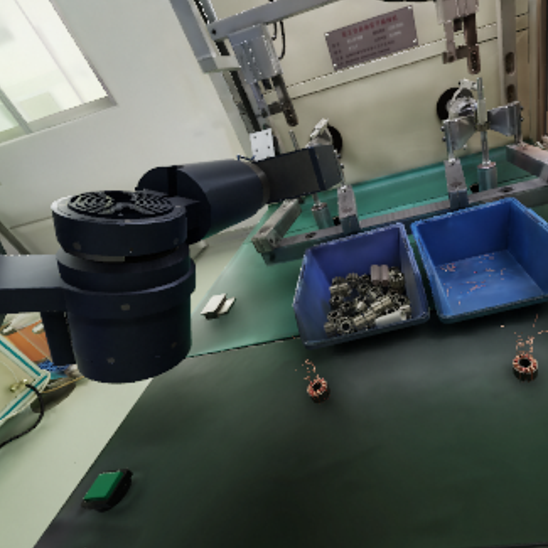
(1) Can you tell me whether the blue bin at pixel (316, 267) or the spot at pixel (486, 75) is closer to the camera?
Solution: The blue bin at pixel (316, 267), by the look of it.
(2) Distance of the blue bin at pixel (316, 267) relative to the spot at pixel (78, 542)?
Solution: I'd say 11.4in.
(3) Less than 9in between the lens and the spot at pixel (481, 120)?
Solution: No.
(4) Camera-wise, the spot at pixel (78, 542) or the spot at pixel (461, 422), which is closer?
Solution: The spot at pixel (461, 422), by the look of it.
